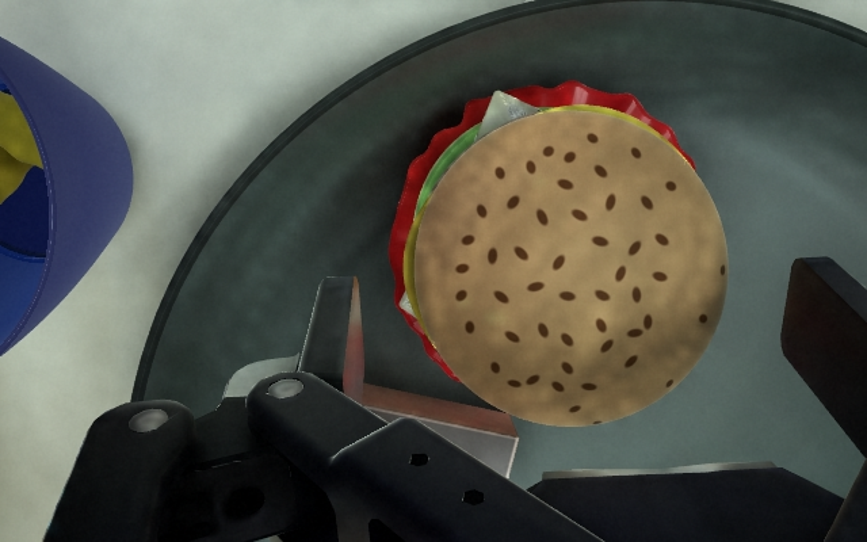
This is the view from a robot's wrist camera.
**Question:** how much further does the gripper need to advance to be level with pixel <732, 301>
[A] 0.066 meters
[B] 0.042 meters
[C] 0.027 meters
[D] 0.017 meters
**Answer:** B

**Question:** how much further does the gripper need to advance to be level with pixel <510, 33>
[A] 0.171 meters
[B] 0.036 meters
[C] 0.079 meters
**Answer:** B

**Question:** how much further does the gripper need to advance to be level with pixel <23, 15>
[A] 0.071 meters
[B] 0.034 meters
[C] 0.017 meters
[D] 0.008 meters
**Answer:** A

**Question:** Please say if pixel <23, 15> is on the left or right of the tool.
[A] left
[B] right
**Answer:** A

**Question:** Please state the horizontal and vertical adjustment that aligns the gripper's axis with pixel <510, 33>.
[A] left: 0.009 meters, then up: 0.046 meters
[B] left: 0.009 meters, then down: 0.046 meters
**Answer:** A

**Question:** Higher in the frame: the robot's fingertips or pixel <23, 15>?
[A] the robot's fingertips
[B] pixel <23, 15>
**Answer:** B

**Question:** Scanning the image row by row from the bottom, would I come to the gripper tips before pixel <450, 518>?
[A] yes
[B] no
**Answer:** B

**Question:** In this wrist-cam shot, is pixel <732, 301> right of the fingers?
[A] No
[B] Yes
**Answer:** B

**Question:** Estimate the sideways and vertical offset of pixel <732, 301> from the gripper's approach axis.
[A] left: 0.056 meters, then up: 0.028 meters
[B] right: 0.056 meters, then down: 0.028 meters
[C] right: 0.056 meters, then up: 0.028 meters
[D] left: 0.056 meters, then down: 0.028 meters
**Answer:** B

